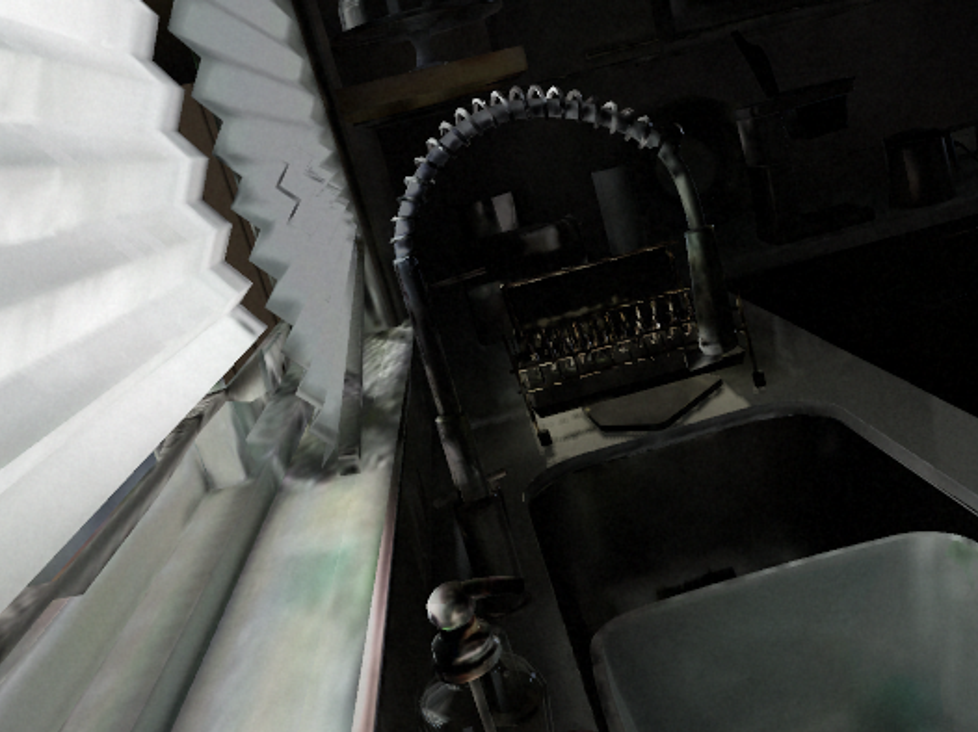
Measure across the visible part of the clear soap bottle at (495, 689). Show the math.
Actual size ≈ 7.3 cm
Opposite edges: (423, 689), (548, 689)
Size in pixels = 548 - 423 = 125 px
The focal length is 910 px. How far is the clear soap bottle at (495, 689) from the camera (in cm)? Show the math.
Distance from the camera = focal length × actual size / size in pixels = 910 × 7.3 / 125 = 53.1 cm
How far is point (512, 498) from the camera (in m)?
1.104
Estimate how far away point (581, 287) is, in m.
1.559
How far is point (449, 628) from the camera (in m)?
0.503
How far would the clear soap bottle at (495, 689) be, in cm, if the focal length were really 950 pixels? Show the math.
Distance from the camera = focal length × actual size / size in pixels = 950 × 7.3 / 125 = 55.5 cm
